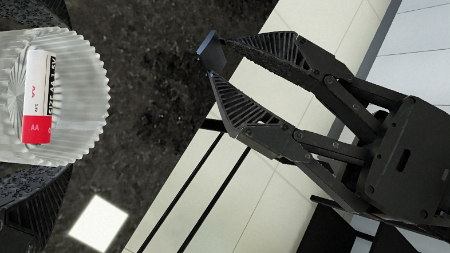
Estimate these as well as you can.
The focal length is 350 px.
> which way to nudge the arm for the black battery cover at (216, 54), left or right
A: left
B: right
B: right
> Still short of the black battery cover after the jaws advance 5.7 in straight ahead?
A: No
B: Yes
A: No
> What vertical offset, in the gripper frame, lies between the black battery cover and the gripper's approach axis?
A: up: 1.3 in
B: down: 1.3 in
A: up: 1.3 in
